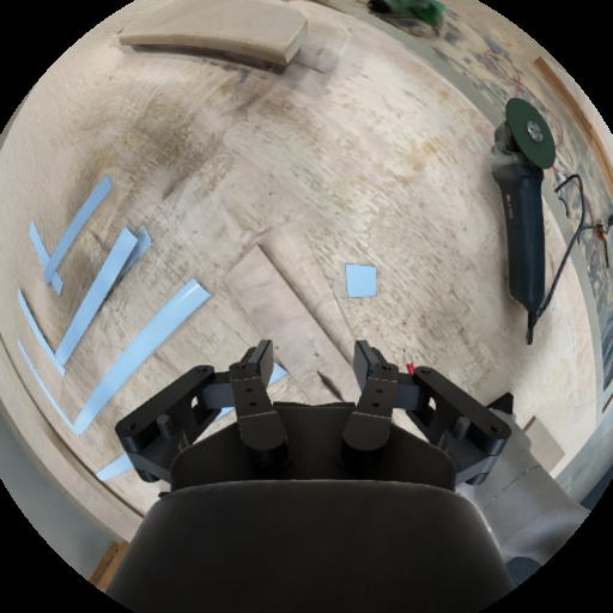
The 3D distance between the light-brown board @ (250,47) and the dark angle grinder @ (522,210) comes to 39.6 cm.
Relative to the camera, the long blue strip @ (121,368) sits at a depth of 31.9 cm.
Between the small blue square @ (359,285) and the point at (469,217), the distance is 18.4 cm.
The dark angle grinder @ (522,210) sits 20.0 cm from the camera.
